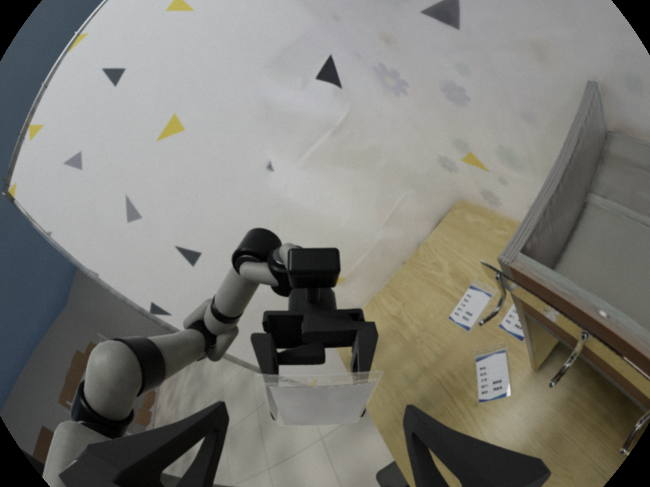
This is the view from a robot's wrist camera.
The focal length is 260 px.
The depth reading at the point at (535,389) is 30.5cm.
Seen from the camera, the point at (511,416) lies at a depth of 30.8cm.
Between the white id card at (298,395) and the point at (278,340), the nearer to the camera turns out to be the white id card at (298,395).
